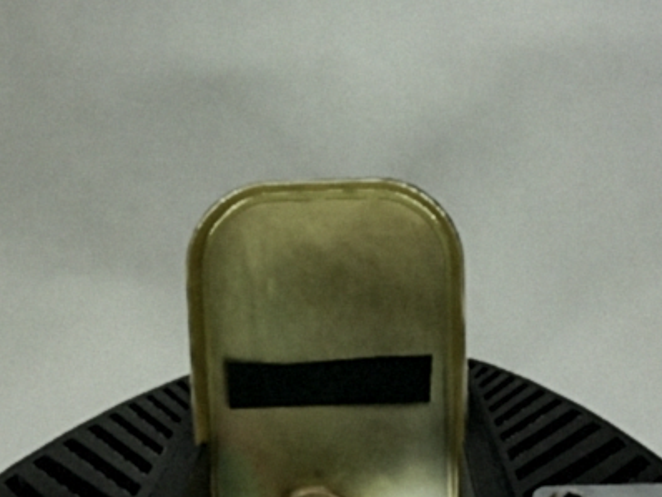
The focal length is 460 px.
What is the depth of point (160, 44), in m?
0.18
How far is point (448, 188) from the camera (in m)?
0.18
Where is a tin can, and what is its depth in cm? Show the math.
Location: (271, 271)
Edge pixels: (193, 423), (467, 416)
Size in pixels = √((467 − 193)² + (423 − 416)²) = 274 px
Actual size ≈ 5.6 cm
Distance = focal length × actual size / size in pixels = 460 × 5.6 / 274 = 9.4 cm
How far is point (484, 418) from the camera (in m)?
0.10
